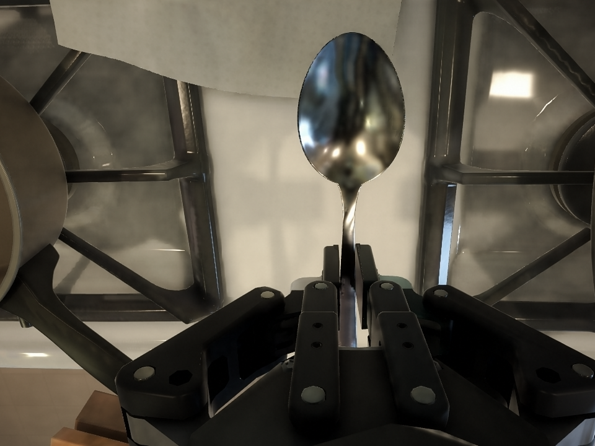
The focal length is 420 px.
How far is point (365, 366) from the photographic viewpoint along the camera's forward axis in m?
0.114

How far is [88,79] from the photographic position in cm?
29.9

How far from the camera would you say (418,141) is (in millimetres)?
262

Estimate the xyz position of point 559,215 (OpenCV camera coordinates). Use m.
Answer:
(0.187, -0.005, 0.288)

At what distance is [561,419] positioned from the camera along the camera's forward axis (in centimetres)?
10.2

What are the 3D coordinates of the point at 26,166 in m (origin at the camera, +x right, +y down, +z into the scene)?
(-0.136, -0.029, 0.223)

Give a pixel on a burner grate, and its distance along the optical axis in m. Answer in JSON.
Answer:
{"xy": [92, 306], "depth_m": 0.324}

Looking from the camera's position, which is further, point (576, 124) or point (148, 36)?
point (576, 124)

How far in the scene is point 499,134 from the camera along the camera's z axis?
28.1 cm

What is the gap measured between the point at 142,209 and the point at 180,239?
0.036 m

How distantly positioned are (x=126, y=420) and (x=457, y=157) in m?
0.223

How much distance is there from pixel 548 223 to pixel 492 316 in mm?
211

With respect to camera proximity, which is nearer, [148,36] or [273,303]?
[273,303]

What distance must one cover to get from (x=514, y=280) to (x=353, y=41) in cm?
18.9

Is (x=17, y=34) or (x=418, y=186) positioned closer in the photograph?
(x=418, y=186)

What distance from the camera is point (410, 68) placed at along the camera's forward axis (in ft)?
0.810

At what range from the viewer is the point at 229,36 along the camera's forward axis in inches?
9.34

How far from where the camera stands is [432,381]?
9.9cm

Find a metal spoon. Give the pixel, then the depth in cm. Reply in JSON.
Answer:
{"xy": [358, 75], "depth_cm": 15.8}
